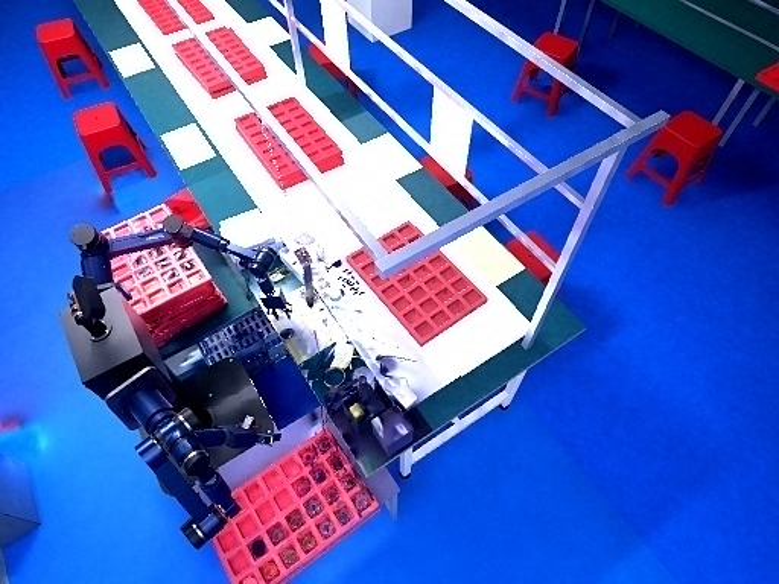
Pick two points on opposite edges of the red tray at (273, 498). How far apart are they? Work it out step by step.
Actual size ≈ 35.0 cm
Edges: (258, 474), (314, 556)
Apparent size = √((314 − 258)² + (556 − 474)²) = 99 px
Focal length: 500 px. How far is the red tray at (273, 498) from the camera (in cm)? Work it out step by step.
Depth = focal length × actual size ÷ apparent size = 500 × 35.0 ÷ 99 = 176.8 cm
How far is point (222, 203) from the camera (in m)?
2.51
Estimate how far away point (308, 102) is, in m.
2.82
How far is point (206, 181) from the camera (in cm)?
260.0
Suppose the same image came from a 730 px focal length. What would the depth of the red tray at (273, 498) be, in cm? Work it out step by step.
Depth = focal length × actual size ÷ apparent size = 730 × 35.0 ÷ 99 = 258.1 cm
